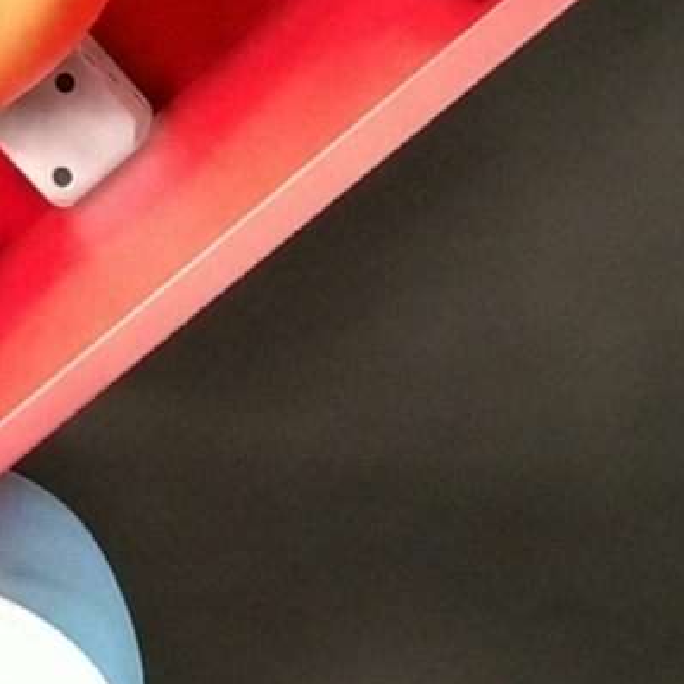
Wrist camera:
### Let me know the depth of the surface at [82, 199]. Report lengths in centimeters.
17.9

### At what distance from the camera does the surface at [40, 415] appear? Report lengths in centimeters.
12.2

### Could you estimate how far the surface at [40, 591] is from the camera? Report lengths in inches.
6.4

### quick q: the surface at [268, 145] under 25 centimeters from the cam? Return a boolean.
True

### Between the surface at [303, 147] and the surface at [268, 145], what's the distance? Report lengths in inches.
0.4

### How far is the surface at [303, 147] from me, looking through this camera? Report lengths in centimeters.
12.0

